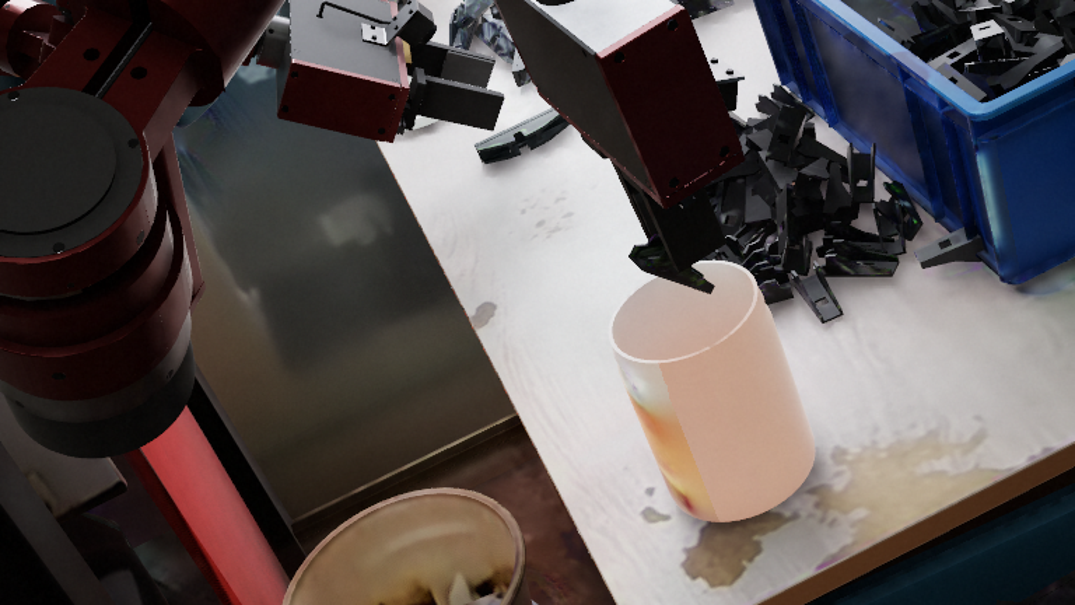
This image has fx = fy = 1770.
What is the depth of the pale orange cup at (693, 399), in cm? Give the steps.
True size: about 8.3 cm
Opposite edges: (638, 419), (789, 366)
Size in the image = sqrt((789 - 638)^2 + (419 - 366)^2) = 160 px
Distance from the camera = focal length * true size / size in the image = 1770 * 8.3 / 160 = 91.8 cm
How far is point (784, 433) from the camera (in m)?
0.922
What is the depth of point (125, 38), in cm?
64.7
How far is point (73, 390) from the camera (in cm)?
65.2
